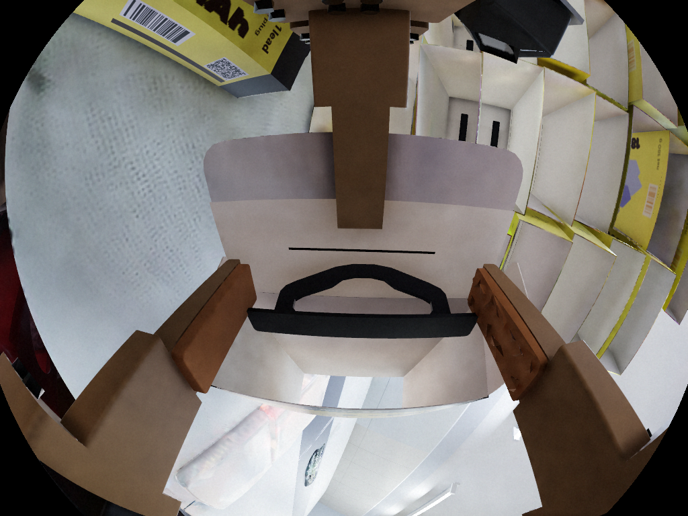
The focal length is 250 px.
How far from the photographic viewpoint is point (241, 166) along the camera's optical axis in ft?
0.233

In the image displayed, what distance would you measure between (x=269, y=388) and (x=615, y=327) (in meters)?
0.284

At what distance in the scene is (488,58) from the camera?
0.120 m

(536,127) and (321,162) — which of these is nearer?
(321,162)

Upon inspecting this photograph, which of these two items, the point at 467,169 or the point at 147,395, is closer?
the point at 147,395

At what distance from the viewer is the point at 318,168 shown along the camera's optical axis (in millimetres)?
71

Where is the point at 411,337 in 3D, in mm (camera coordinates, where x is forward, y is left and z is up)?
(66, -19, -22)

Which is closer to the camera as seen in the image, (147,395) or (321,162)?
(147,395)

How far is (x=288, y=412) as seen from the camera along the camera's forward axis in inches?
11.24

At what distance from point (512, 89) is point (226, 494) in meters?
0.559

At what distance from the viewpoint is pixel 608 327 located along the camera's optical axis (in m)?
0.129

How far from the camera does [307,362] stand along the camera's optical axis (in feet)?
0.674

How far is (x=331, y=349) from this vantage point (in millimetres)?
167

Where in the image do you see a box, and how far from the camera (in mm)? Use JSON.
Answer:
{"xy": [618, 205], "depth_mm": 114}

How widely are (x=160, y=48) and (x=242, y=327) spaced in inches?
5.75

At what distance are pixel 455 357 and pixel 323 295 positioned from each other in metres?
0.077

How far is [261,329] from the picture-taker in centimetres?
6.9

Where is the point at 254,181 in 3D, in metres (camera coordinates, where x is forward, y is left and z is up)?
(0.074, 0.028, 0.024)
